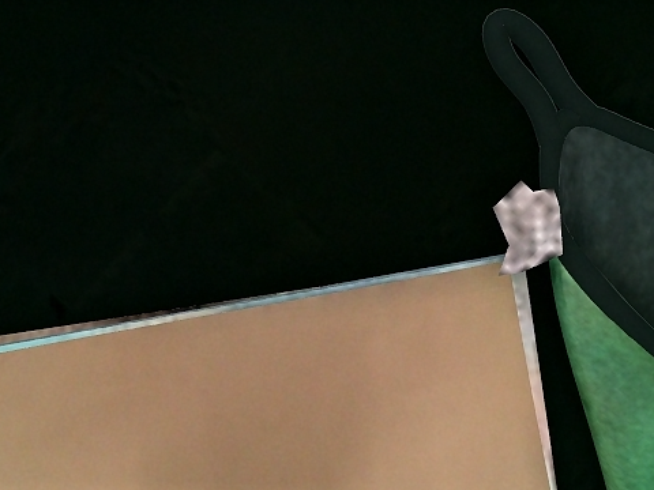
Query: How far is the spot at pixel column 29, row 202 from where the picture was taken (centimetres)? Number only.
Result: 24.4
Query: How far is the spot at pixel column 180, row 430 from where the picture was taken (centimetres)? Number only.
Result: 24.3
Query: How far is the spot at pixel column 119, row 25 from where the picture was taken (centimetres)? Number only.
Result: 24.2
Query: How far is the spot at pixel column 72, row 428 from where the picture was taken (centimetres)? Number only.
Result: 24.2
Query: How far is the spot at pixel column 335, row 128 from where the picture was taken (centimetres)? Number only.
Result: 24.7
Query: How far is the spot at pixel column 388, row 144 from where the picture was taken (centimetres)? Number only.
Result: 24.8
